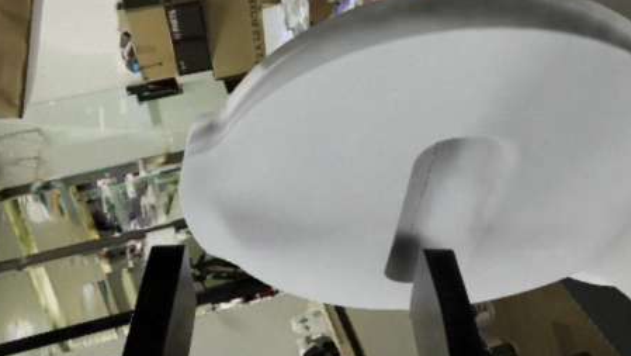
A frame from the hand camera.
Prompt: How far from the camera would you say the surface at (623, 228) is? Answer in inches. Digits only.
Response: 5

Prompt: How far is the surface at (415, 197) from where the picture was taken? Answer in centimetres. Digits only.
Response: 14

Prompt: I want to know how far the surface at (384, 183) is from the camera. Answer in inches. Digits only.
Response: 5

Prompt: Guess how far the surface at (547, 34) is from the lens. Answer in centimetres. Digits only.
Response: 9

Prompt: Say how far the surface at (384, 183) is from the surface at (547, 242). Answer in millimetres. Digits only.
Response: 49

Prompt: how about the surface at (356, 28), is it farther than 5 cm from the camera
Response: yep

